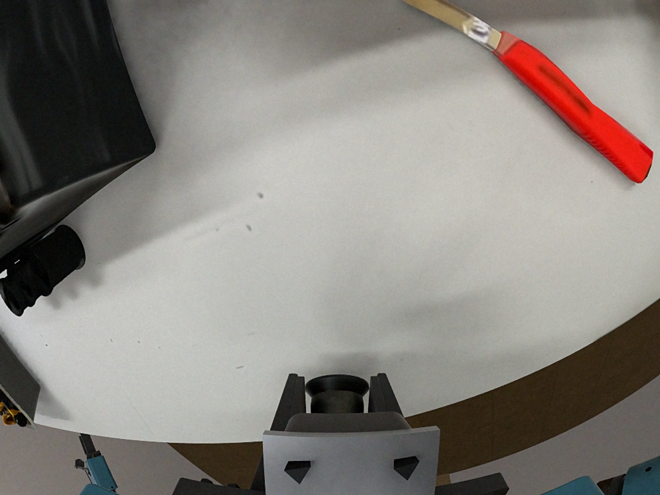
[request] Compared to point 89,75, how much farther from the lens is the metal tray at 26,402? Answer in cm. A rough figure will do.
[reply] 12 cm
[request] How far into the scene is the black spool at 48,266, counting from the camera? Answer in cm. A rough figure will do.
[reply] 11 cm
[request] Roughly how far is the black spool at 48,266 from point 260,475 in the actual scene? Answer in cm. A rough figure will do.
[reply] 14 cm
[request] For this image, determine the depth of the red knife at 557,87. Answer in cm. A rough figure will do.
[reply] 9 cm
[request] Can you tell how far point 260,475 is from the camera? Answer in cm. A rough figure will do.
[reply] 7 cm
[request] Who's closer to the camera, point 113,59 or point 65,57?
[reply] point 65,57
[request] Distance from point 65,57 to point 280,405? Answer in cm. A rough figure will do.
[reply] 15 cm
